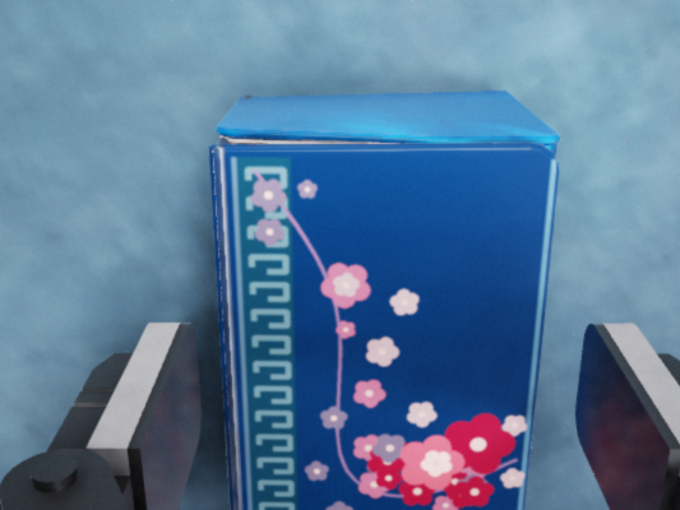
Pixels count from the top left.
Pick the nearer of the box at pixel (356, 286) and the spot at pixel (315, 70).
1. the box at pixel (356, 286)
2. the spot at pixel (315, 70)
1. the box at pixel (356, 286)

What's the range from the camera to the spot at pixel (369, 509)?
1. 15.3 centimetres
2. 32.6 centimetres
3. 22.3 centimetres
1. 15.3 centimetres

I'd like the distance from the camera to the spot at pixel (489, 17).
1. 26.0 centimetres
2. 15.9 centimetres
2. 15.9 centimetres

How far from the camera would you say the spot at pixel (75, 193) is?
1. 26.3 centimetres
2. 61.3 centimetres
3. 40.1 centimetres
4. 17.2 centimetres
4. 17.2 centimetres

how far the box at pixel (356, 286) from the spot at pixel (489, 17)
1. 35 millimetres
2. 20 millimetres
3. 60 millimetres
3. 60 millimetres

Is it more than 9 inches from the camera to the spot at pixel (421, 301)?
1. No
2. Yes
1. No

